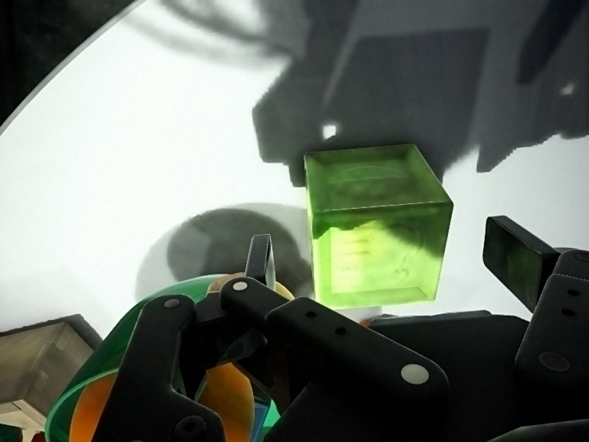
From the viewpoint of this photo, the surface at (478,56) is 17.1 centimetres away.
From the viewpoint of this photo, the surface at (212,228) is 22.0 centimetres away.
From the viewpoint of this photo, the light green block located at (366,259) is 16.7 centimetres away.
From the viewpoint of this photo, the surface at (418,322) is 9.7 centimetres away.
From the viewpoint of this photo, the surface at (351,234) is 16.0 centimetres away.
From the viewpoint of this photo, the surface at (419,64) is 17.2 centimetres away.
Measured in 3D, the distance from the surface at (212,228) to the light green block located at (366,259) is 9.2 centimetres.
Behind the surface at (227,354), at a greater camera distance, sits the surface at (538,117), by 7.4 centimetres.
